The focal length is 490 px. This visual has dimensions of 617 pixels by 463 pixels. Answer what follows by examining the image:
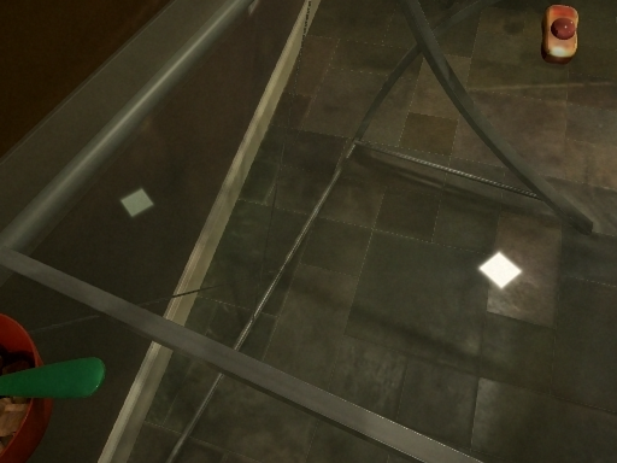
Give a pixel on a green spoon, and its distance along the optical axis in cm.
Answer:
[88, 374], 28.1 cm

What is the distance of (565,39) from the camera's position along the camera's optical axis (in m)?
0.49

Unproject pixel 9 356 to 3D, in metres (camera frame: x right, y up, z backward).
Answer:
(-0.214, -0.089, -0.352)

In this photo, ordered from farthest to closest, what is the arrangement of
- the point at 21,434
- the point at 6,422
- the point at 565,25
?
the point at 565,25, the point at 6,422, the point at 21,434

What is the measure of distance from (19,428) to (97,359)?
5.6cm

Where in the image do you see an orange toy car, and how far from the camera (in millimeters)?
(557, 30), 488 millimeters

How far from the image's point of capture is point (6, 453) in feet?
0.91

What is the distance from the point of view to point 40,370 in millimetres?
294

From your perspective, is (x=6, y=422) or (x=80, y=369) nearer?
(x=80, y=369)

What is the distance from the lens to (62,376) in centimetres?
28.6

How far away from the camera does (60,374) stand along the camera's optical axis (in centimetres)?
28.7

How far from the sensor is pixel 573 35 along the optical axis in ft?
1.60

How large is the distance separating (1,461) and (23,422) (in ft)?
0.07

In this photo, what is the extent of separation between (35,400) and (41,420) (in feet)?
0.08

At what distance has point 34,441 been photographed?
0.31 metres

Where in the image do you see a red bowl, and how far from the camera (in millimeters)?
(36, 416), 299 millimeters

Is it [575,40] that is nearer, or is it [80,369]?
[80,369]

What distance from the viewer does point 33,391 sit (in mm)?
288

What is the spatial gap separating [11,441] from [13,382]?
35 millimetres

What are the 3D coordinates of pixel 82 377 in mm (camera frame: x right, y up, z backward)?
(-129, -83, -281)
